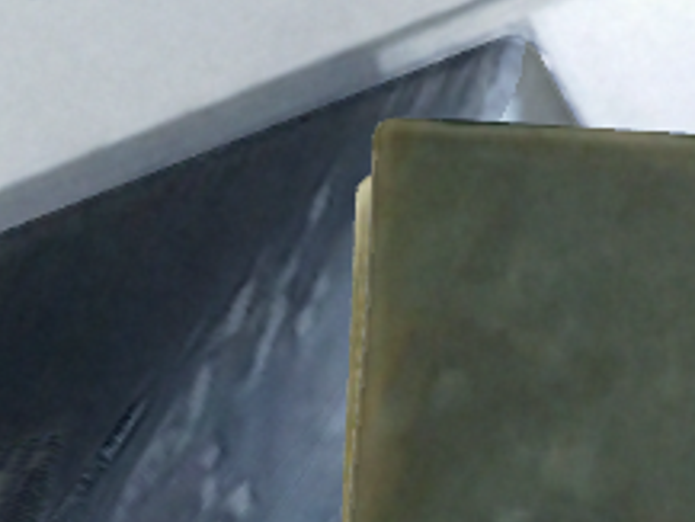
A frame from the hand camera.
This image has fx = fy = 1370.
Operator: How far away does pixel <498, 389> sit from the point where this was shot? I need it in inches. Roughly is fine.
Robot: 7 in
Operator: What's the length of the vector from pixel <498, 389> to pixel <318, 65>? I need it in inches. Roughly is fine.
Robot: 3 in
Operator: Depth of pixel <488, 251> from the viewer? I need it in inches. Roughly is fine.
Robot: 7 in
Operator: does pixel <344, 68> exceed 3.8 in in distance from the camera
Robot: Yes
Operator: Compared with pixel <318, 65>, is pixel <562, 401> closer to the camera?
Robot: Yes
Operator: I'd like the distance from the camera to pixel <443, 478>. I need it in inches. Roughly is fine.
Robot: 7 in
